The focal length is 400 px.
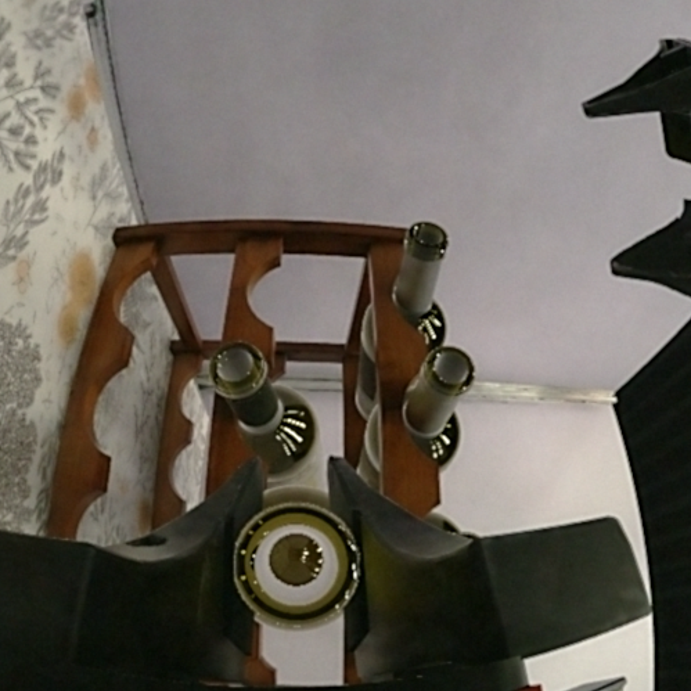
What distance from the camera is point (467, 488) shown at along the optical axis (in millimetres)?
694

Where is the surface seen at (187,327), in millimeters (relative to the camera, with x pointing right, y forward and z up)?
(-183, 440, 25)

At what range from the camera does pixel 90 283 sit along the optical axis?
0.902 feet

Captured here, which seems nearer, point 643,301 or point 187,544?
point 187,544

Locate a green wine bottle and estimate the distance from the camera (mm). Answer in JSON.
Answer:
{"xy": [291, 580], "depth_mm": 311}

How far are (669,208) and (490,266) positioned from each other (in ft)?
1.01

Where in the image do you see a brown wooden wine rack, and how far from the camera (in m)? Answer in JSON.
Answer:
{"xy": [375, 287], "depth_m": 0.309}

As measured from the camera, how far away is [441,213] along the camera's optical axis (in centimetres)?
48.6

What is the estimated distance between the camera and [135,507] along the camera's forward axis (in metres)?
0.35

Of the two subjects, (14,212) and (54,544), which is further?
(14,212)

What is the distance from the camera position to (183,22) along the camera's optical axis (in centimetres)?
27.7

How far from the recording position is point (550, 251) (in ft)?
1.73

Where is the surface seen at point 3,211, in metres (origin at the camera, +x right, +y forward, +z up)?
(-0.189, 0.160, 0.087)

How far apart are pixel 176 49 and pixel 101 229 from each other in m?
0.20

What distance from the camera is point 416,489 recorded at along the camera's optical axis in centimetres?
23.3

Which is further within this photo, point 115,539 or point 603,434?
point 603,434

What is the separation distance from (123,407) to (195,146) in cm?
29.5

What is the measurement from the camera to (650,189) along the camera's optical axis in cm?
41.9

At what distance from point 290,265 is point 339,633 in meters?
0.57
